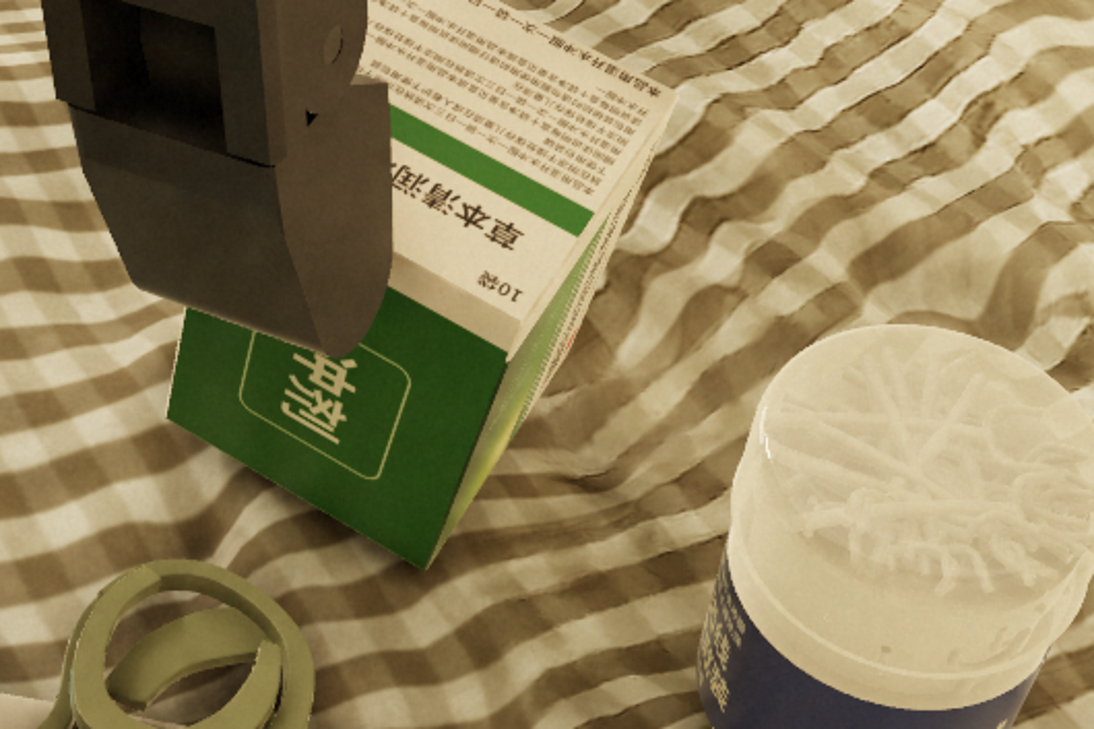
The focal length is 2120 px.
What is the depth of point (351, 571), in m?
0.453
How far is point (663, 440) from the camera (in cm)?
49.3
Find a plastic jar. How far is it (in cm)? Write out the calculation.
Location: (830, 589)
Edge pixels: (731, 520), (1064, 631)
Size in pixels = sqrt((1064 - 731)**2 + (631 - 520)**2) = 351 px
Real size ~ 5.9 cm
Depth = focal length * real size / size in pixels = 2120 * 5.9 / 351 = 35.6 cm
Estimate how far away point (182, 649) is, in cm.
42.4
